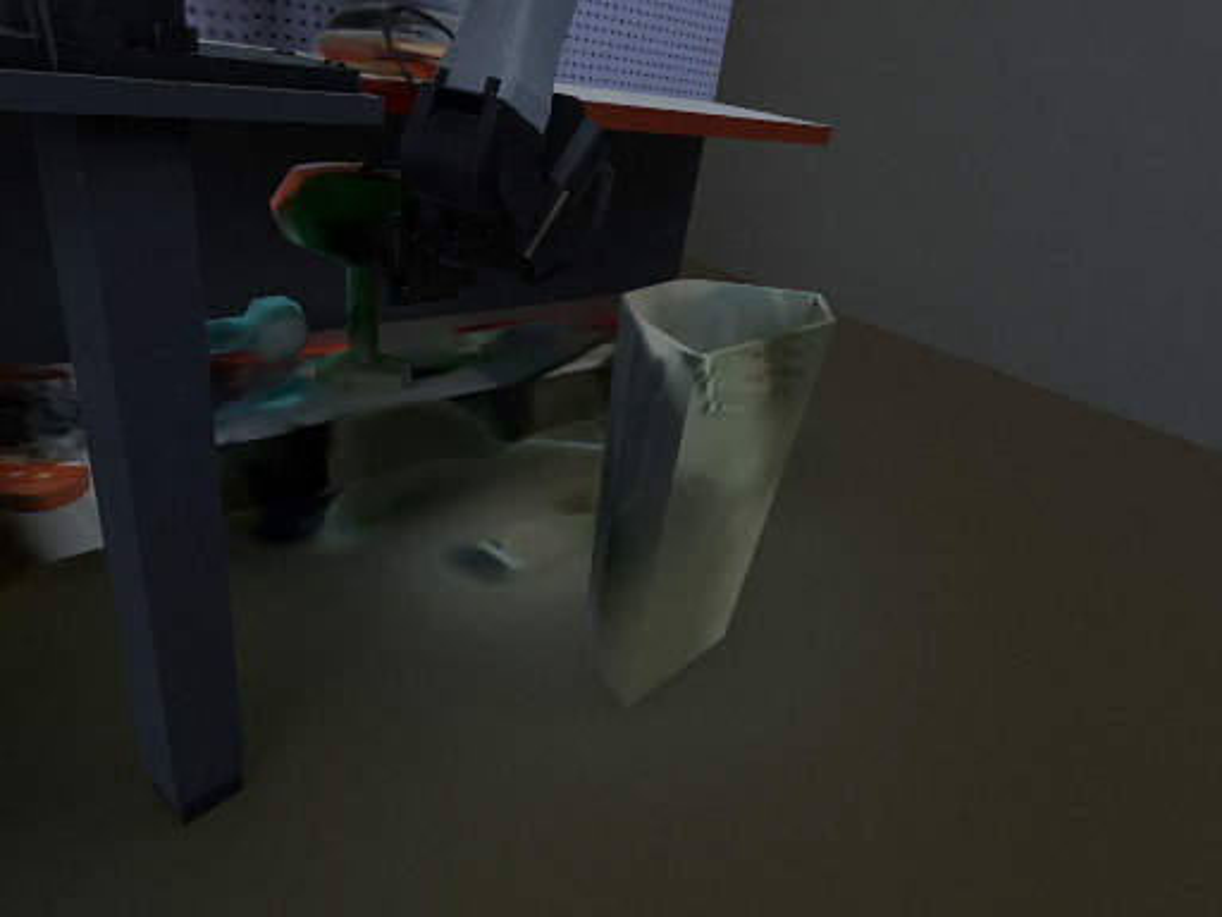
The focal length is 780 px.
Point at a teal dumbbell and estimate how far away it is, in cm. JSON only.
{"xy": [285, 321], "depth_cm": 87.4}
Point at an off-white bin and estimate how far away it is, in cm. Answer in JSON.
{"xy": [662, 564], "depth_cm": 54.3}
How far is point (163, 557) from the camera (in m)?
0.392
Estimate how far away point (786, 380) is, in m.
0.557
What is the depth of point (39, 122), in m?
0.310
